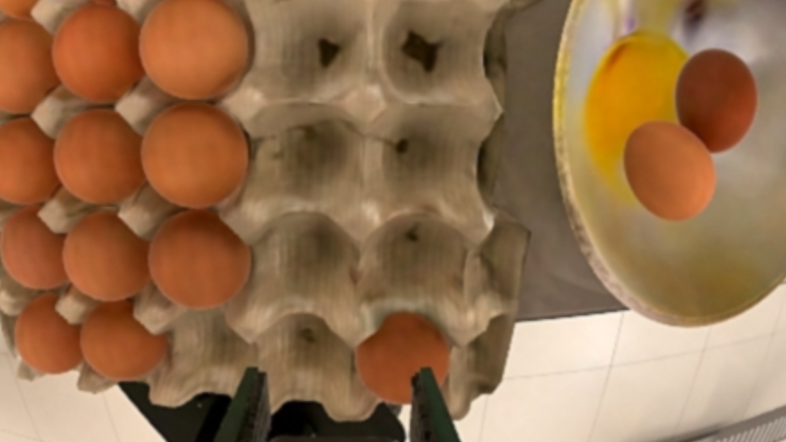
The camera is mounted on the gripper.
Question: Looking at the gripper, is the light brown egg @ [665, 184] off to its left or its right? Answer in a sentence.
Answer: It's right for the light brown egg @ [665, 184].

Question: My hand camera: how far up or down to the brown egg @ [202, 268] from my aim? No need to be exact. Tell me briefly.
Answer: Roughly 4 cm up.

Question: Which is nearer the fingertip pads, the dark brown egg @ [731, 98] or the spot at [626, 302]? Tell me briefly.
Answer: Nearer: the spot at [626, 302]

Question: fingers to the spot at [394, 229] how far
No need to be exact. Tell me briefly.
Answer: 9 cm away.

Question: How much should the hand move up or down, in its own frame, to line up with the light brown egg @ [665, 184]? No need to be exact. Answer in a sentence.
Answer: The light brown egg @ [665, 184] is 7 cm up.

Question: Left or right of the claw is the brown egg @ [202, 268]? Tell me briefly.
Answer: Left for the brown egg @ [202, 268].

